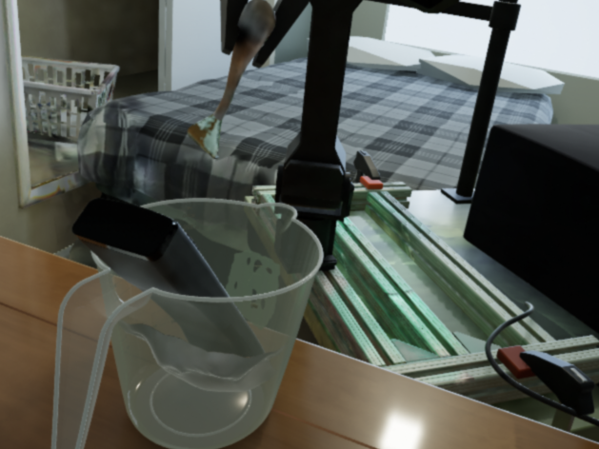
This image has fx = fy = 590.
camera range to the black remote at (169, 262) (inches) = 11
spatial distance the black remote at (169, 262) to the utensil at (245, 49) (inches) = 4
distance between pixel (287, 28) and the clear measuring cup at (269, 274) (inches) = 8
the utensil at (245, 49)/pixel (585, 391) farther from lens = pixel (585, 391)
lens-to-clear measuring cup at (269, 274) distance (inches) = 17
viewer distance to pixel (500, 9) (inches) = 38
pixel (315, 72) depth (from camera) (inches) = 23
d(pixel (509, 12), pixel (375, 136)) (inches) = 39
